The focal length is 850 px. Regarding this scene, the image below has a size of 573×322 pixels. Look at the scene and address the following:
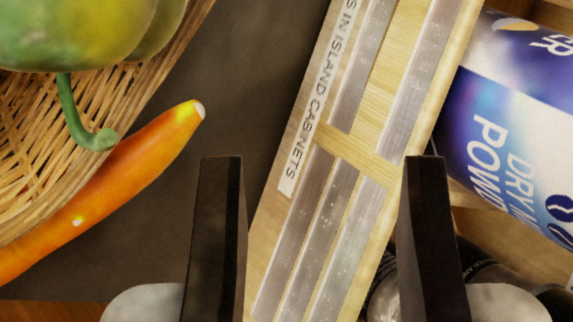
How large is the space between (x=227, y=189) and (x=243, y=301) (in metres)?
0.02

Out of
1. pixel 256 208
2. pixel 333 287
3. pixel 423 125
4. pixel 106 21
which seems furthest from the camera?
pixel 256 208

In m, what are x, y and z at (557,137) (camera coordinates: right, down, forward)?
(0.096, -0.008, 0.298)

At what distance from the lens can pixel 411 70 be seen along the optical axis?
0.34m

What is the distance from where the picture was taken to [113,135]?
277 millimetres

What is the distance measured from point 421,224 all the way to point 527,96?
0.656 feet

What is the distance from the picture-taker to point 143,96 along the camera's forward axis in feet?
0.99

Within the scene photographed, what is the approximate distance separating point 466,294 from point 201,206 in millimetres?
42

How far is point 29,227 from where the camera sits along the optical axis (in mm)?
297

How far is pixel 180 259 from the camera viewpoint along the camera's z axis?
412 mm

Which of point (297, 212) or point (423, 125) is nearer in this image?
point (423, 125)

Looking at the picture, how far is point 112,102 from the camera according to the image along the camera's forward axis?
30.6 cm

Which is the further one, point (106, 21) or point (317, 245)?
point (317, 245)

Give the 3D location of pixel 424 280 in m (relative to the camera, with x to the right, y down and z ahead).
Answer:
(0.020, 0.017, 0.121)

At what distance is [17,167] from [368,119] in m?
0.14

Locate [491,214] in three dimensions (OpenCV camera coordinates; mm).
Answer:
(113, 30, 468)

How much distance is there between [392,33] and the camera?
356 millimetres

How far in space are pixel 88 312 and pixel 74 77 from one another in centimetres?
12.2

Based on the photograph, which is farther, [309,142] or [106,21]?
[309,142]

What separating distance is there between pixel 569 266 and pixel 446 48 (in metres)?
0.16

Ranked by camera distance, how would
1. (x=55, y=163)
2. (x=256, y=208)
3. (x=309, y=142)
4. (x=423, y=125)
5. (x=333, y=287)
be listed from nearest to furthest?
(x=55, y=163), (x=423, y=125), (x=333, y=287), (x=309, y=142), (x=256, y=208)

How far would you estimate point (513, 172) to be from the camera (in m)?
0.32

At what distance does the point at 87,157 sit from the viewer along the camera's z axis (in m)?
0.30
